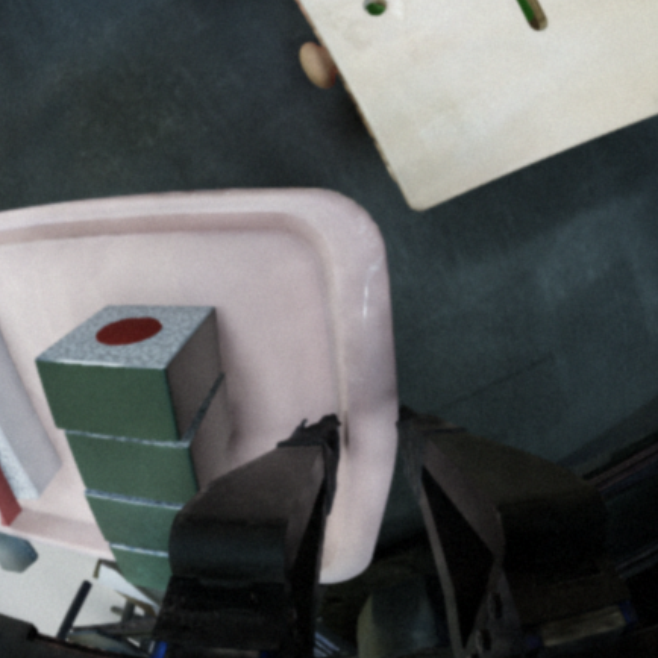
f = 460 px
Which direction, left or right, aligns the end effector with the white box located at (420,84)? right
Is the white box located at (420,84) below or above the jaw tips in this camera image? above
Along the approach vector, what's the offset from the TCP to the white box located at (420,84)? ~45 millimetres
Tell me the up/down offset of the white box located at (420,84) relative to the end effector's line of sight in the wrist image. up: 106 millimetres
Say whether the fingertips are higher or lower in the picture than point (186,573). higher
